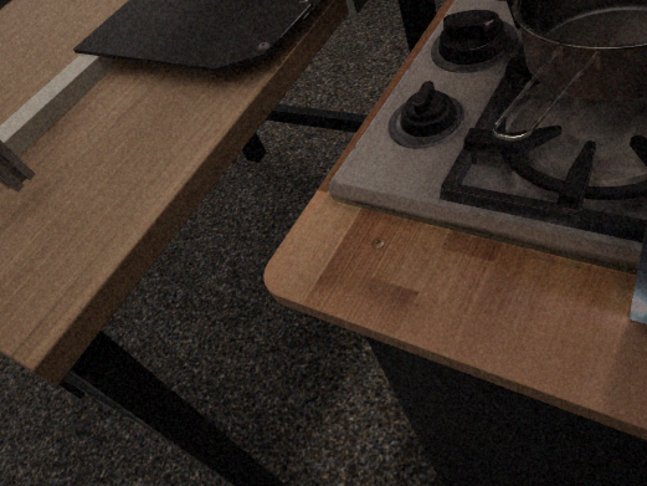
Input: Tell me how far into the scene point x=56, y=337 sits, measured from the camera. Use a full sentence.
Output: In camera coordinates, point x=56, y=337 has a depth of 370 millimetres.
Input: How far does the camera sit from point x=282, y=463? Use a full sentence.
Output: Along the camera's viewing axis, point x=282, y=463 is 830 millimetres out.
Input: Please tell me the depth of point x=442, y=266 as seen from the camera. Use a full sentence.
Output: The depth at point x=442, y=266 is 309 millimetres.
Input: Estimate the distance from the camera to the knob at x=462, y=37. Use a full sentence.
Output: Along the camera's viewing axis, the knob at x=462, y=37 is 388 millimetres out.
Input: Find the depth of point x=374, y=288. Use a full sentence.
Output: Point x=374, y=288 is at a depth of 314 millimetres.
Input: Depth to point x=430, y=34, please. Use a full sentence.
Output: From the lens, point x=430, y=34 is about 444 millimetres away.
